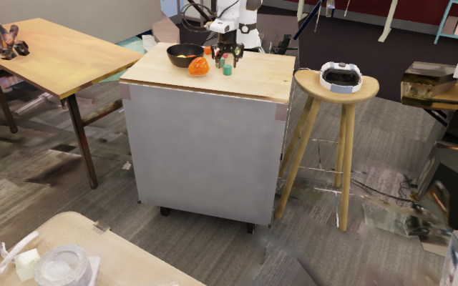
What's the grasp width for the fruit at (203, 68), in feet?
Close to 0.3 feet.
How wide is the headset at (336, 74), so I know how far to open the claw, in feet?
I'd estimate 0.7 feet.
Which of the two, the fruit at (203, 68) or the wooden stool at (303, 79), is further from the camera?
the wooden stool
